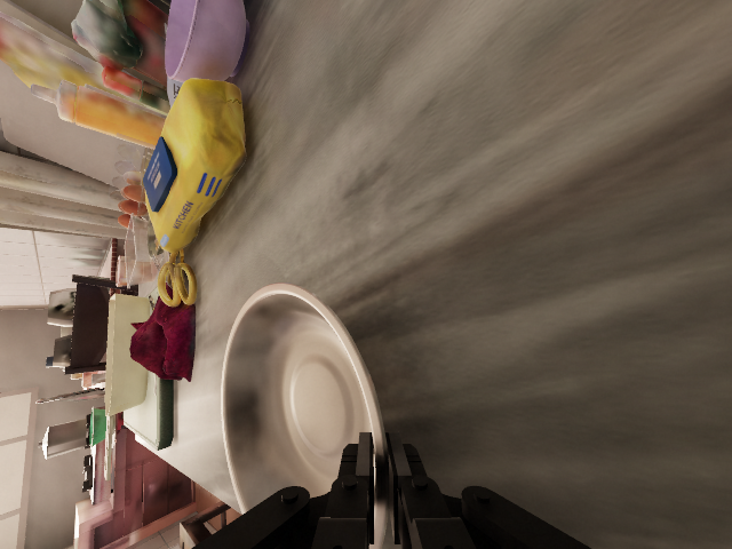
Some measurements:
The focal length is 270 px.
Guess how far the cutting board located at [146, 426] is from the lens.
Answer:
20.4 inches.
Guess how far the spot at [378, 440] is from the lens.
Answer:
4.4 inches.
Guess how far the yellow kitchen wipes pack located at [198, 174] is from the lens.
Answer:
12.8 inches.
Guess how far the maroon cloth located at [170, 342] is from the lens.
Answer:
16.5 inches.
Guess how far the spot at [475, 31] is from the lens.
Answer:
5.8 inches.
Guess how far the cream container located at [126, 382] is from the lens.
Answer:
19.8 inches.
